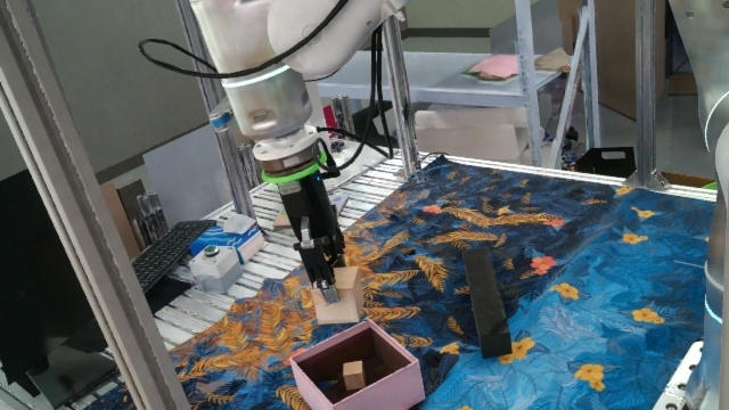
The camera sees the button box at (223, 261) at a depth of 1.47 m.
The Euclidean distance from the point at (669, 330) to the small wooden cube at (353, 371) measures 0.49 m.
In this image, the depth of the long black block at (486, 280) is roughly 1.27 m.
